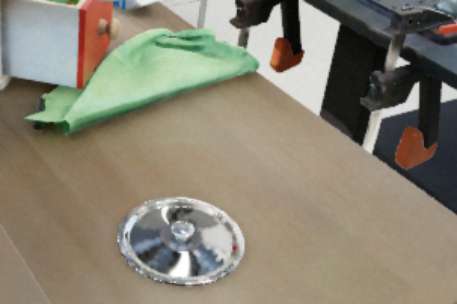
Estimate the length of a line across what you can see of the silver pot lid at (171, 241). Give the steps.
True span: about 9.8 cm
Edges: (118, 241), (244, 241)
Apparent span = 244 - 118 = 126 px
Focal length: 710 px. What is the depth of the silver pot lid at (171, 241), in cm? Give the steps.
Depth = focal length * true span / apparent span = 710 * 9.8 / 126 = 55.2 cm
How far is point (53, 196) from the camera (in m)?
0.579
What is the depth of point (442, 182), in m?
1.364
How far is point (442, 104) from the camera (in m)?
1.641
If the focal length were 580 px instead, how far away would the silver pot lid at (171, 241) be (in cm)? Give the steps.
Depth = focal length * true span / apparent span = 580 * 9.8 / 126 = 45.1 cm
